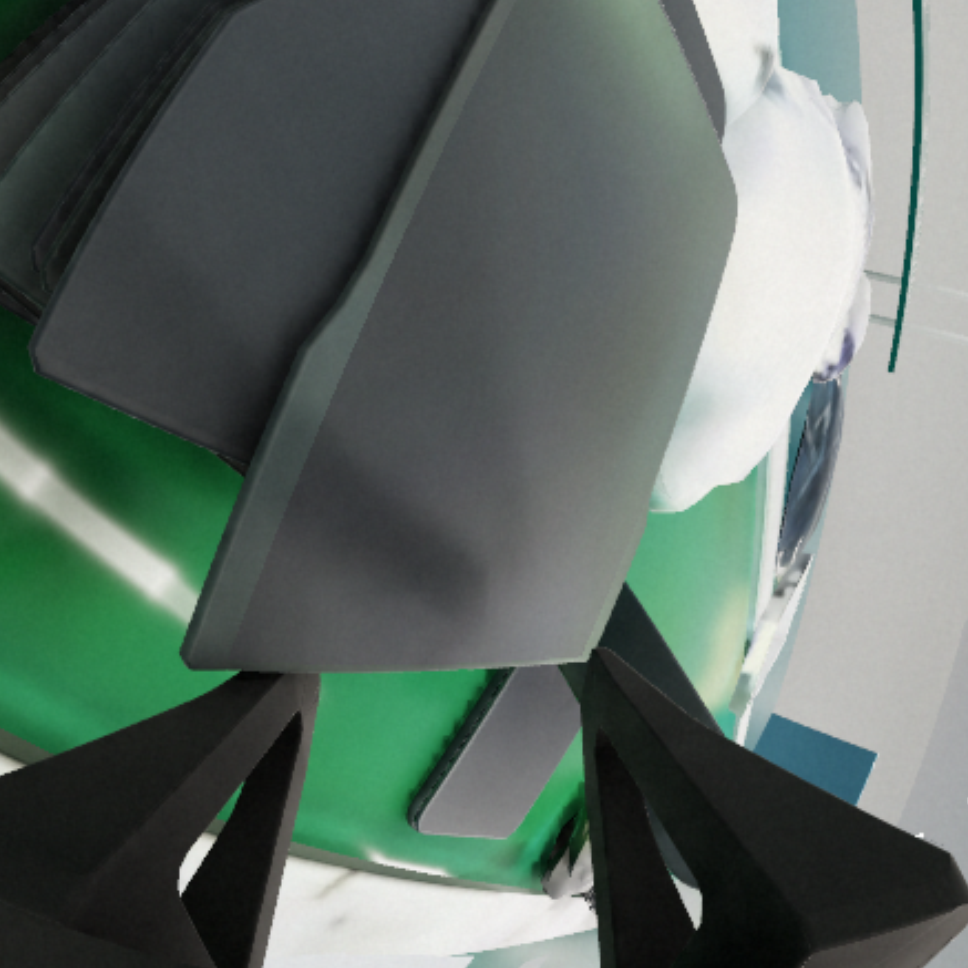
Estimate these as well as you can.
the spot at pixel (612, 457) L/R of the jaws: Right
the dark grey plate located at (510, 477) sideways distance from gripper: Right: 1.0 centimetres
Cam-frame end effector up/down to face the dark grey plate located at (510, 477): Up
forward gap from fingertips along the tool axis to the dark grey plate located at (510, 477): 1.8 centimetres
in-hand camera vertical offset from the gripper's centerline to the spot at pixel (612, 457): Up: 2.0 centimetres
jaw tips to the spot at pixel (612, 457) forward along the gripper's pointing direction: 5.0 centimetres
